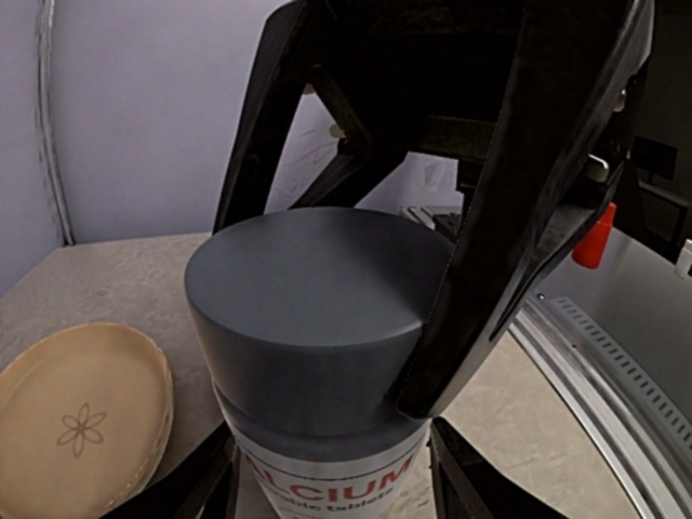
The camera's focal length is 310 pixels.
> how much deeper in the frame is point (x=58, y=148) than the white bottle at pixel (x=683, y=262)
Report lengths in m. Reply in plain English.
Seen from the camera, point (x=58, y=148) lies further off than the white bottle at pixel (x=683, y=262) by about 0.07 meters.
> Give an estimate of the distance between point (x=58, y=148) and the calcium bottle at pixel (x=267, y=310). Report lengths in m. Reply in plain English.
The distance separating point (x=58, y=148) and the calcium bottle at pixel (x=267, y=310) is roughly 0.75 meters.
> What is the distance between the camera and the calcium bottle at pixel (x=267, y=310) (m)? Reply in plain English.
From where the picture was taken, the calcium bottle at pixel (x=267, y=310) is about 0.04 meters away.
